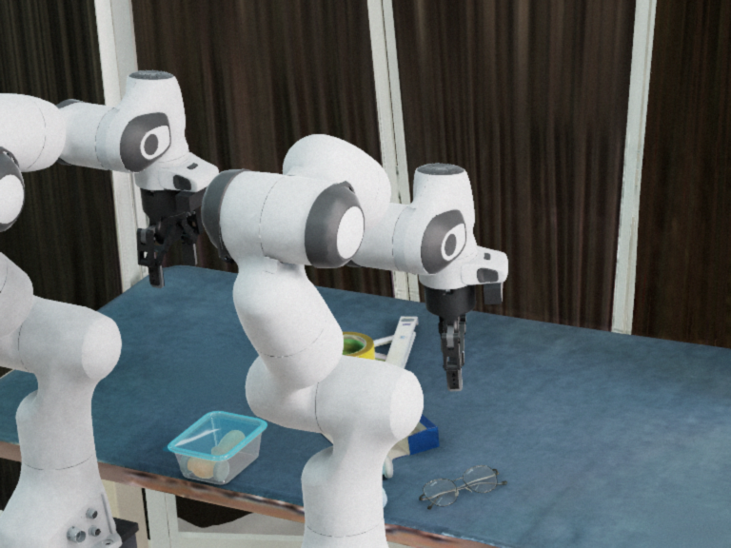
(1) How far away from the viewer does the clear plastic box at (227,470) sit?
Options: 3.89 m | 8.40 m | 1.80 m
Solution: 3.89 m
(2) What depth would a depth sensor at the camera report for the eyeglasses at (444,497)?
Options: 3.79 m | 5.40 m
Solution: 3.79 m
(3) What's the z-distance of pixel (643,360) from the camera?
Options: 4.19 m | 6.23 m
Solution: 4.19 m
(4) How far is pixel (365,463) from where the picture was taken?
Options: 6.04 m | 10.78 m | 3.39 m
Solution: 3.39 m
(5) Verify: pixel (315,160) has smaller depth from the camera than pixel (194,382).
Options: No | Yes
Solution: Yes
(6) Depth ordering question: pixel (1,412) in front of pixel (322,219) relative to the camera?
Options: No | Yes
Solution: No
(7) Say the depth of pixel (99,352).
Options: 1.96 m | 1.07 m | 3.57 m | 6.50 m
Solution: 3.57 m
